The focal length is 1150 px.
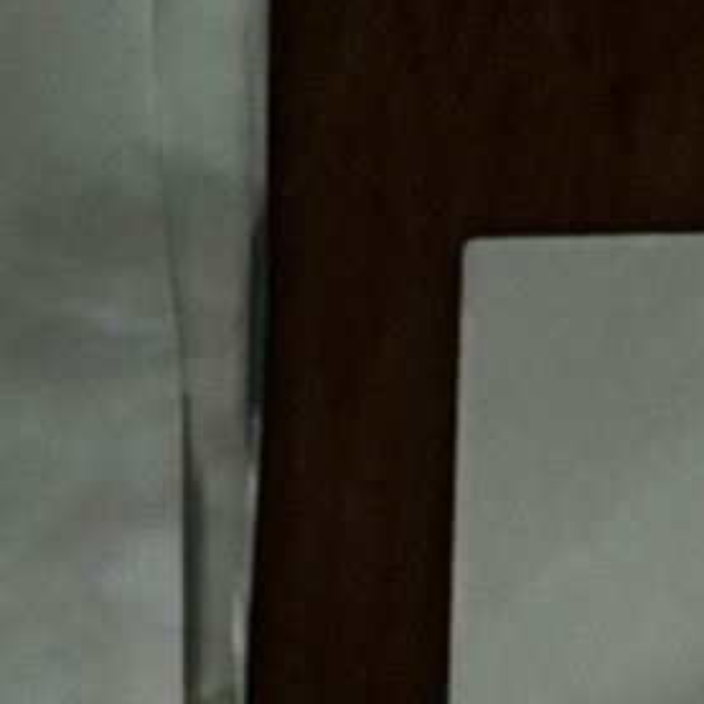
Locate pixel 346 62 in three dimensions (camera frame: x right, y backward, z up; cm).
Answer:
(-0.1, -45.4, 11.3)

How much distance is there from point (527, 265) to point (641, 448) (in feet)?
0.254

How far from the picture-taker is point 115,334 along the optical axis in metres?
0.425

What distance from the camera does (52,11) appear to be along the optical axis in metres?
0.427

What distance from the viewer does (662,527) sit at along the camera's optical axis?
382 mm

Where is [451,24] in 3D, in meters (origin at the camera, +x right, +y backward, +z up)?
(0.038, -0.438, 0.125)

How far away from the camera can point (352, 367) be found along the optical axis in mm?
442

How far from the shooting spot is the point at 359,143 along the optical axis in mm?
449

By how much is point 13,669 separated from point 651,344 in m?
0.238

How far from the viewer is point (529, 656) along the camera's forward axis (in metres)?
0.397

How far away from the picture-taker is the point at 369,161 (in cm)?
44.7

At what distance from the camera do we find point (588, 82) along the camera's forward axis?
1.360ft

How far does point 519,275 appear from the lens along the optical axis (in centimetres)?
41.0

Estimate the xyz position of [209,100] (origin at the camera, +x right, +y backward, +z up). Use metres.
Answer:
(-0.053, -0.453, 0.096)

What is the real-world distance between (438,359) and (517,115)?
0.095m
